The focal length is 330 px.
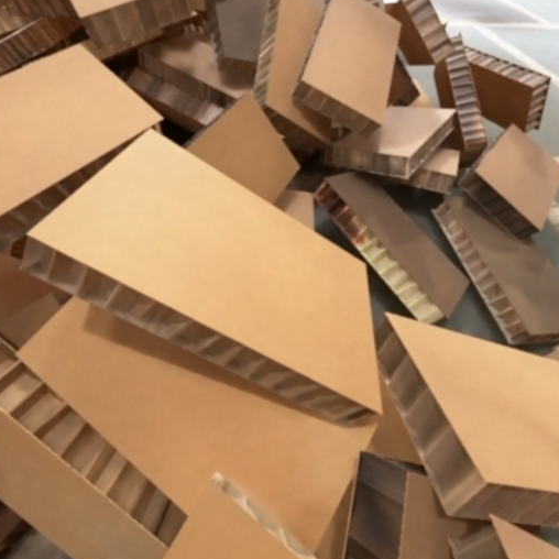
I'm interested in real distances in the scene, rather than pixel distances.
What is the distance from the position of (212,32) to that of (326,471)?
435 mm

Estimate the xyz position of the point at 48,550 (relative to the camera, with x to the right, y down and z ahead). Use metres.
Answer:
(-0.161, 0.174, 0.268)

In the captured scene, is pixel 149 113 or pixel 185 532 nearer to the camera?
pixel 185 532

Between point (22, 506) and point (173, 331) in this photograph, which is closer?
point (173, 331)

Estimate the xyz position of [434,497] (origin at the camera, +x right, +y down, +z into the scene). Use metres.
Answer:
(0.070, 0.092, 0.180)

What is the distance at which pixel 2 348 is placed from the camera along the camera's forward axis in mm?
183

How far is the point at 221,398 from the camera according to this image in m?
0.196

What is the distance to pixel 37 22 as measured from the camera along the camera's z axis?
0.304m

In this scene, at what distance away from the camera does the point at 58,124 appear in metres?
0.181

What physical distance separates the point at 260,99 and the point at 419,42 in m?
0.258

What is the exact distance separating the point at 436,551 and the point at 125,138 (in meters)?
0.263

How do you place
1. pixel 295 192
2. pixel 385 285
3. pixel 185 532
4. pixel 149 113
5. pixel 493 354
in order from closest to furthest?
pixel 185 532 → pixel 149 113 → pixel 493 354 → pixel 295 192 → pixel 385 285

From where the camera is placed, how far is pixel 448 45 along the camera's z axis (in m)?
0.369

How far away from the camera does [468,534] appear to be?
0.660ft

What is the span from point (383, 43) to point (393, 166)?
0.494 feet

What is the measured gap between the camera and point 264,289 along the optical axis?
17.8 centimetres

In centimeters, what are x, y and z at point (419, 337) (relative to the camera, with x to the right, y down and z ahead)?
(8.7, 2.7, 22.3)

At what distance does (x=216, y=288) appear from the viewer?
160 millimetres

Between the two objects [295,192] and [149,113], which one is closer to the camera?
[149,113]

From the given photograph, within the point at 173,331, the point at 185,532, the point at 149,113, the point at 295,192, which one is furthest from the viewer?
the point at 295,192

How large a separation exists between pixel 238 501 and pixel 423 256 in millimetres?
295

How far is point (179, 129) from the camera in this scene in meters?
0.495

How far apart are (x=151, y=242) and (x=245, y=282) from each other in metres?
0.051
